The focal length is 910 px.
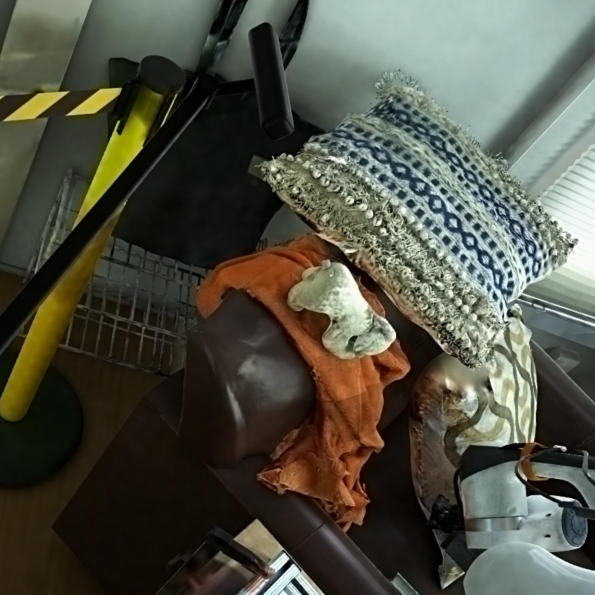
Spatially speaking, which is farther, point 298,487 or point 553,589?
point 298,487

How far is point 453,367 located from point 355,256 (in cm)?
27.4

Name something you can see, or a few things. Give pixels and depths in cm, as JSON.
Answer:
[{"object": "plush toy", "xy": [336, 301], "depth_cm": 137.3}, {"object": "wire basket", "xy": [103, 257], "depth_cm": 191.1}]

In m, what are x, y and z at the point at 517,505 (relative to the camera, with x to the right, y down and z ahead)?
(0.327, 0.310, 1.353)

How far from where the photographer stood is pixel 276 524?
1430 millimetres

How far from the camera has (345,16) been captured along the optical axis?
5.749ft

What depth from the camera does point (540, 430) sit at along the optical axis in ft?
6.38

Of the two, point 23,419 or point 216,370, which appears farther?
point 23,419

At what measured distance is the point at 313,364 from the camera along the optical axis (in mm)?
1427

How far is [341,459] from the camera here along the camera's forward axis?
1.52 metres

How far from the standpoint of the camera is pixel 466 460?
4.531 feet

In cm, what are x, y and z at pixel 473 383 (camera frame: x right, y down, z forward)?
(30.6, 15.1, 159.1)

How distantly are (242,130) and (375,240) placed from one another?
517 mm

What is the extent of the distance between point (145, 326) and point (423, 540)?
2.624 feet

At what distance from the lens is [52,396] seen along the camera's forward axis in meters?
2.08

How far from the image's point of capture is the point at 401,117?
5.574ft

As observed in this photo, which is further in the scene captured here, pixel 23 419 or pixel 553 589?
pixel 23 419

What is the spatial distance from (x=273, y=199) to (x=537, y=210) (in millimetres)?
557
